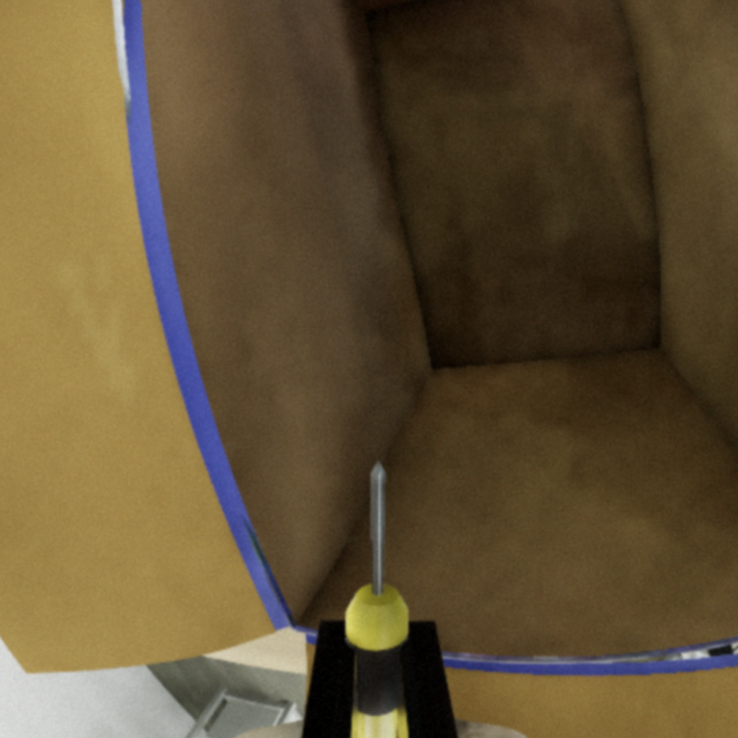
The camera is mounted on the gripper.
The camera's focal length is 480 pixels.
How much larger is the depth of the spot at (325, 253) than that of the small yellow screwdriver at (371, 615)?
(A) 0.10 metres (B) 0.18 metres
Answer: A
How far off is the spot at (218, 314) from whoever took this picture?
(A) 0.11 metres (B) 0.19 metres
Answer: A
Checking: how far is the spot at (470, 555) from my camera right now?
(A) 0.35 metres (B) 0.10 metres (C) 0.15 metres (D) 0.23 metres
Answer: C
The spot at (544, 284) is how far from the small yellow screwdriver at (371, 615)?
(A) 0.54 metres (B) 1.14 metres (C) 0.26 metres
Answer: C
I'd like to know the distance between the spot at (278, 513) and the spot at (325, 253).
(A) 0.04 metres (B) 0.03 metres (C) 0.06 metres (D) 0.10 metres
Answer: D
